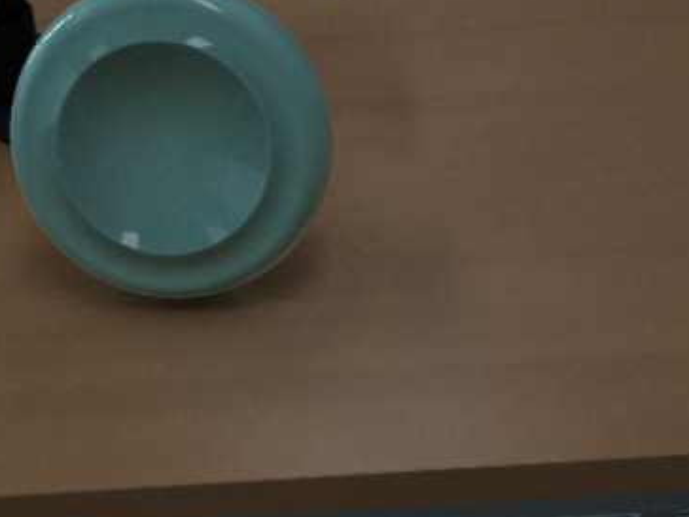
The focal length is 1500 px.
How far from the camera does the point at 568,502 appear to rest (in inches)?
31.51

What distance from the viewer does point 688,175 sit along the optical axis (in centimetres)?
95.4

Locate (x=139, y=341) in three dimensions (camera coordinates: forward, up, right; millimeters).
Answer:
(825, -46, -114)

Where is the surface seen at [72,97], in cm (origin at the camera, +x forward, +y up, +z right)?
(80.7, 8.7, -14.7)

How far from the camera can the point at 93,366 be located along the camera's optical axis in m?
0.808

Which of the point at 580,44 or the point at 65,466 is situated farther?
the point at 580,44

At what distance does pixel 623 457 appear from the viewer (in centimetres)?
73.3

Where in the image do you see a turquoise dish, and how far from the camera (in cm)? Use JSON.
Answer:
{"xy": [123, 175], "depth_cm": 81.7}

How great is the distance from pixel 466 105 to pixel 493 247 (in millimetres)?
182

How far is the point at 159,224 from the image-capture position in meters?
0.824

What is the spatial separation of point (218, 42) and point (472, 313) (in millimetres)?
205

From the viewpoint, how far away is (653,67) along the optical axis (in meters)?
1.081

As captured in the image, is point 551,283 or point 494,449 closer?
point 494,449

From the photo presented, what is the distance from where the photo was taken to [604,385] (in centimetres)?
78.0

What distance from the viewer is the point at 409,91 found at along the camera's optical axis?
106.4cm

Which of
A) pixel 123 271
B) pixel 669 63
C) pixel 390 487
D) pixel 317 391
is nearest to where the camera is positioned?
pixel 390 487

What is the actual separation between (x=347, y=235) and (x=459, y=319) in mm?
109

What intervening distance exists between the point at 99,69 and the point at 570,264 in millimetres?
293
